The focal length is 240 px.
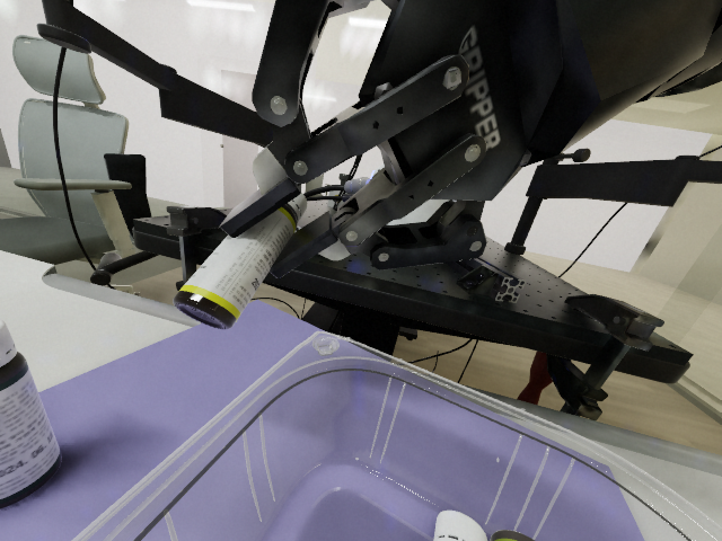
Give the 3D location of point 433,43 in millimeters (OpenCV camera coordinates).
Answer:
(23, -72, 76)

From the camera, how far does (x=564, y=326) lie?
25.7 cm

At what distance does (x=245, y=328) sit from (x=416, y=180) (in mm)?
210

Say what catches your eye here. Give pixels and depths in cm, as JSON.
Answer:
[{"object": "bottle", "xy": [219, 295], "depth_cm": 9.0}]

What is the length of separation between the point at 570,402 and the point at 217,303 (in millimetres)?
365

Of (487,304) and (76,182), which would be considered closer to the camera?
(487,304)

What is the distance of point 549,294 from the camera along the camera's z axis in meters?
0.343

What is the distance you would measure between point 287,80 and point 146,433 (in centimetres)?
18.6

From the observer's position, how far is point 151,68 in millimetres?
323

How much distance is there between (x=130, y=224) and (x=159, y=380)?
1.422 metres

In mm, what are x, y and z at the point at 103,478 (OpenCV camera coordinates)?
(-120, 97, 112)

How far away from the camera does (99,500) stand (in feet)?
0.344

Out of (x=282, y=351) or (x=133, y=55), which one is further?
(x=133, y=55)

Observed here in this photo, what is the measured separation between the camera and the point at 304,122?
0.085 m

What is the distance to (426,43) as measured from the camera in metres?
0.076

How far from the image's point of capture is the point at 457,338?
163.4 centimetres

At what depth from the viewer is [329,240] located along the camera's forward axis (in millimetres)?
110

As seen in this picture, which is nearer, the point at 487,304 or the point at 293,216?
the point at 293,216
